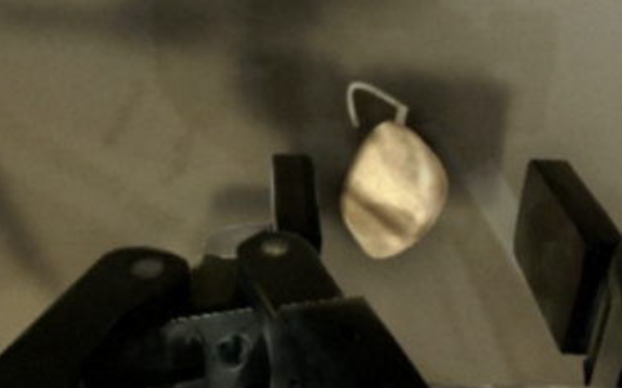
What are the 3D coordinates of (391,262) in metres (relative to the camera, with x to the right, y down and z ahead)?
(0.019, 0.016, 0.198)

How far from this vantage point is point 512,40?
178mm

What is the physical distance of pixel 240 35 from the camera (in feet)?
0.573

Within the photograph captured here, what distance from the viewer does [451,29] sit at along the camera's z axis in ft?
0.578

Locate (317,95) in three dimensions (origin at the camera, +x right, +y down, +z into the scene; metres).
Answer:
(0.001, -0.021, 0.181)

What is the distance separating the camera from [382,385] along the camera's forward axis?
0.090 meters

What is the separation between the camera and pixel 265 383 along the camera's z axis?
129mm

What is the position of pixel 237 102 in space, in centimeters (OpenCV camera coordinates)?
(-1.6, -2.0, 18.0)

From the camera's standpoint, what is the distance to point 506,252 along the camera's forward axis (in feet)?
0.650

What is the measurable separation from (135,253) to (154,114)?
6.7 centimetres

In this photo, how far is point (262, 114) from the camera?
182 millimetres

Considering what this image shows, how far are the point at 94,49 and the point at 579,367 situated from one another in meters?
0.141

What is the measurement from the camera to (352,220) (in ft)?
0.601

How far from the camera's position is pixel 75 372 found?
9.3 centimetres
